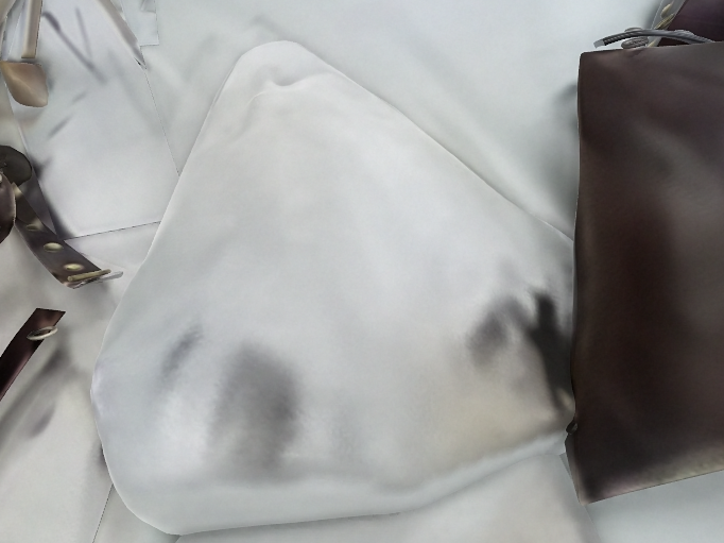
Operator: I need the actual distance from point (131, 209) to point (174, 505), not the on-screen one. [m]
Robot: 0.265 m
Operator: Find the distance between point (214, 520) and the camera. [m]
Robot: 0.302 m
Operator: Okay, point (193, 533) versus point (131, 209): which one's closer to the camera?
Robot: point (193, 533)
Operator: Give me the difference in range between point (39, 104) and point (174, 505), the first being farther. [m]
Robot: 0.175 m
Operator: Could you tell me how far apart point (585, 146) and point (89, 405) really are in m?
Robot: 0.449 m
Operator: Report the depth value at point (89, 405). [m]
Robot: 0.369 m
